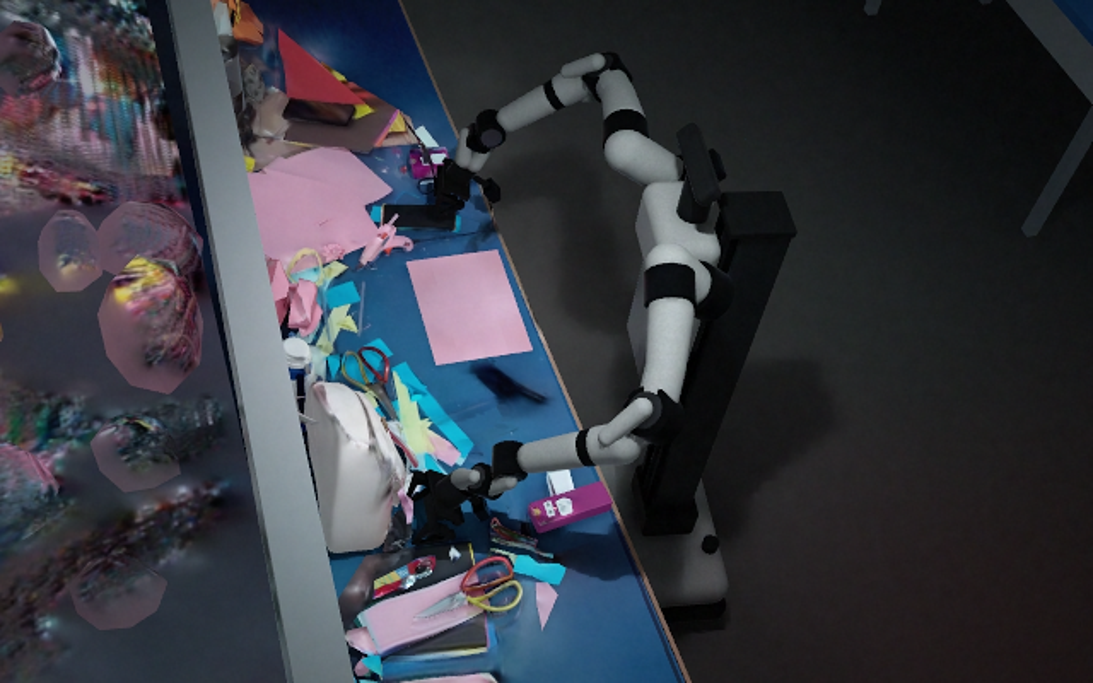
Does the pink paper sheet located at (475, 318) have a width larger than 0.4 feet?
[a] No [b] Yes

b

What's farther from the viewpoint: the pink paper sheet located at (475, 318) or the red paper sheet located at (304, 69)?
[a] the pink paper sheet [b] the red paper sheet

b

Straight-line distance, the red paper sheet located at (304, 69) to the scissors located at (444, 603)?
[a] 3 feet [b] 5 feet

b

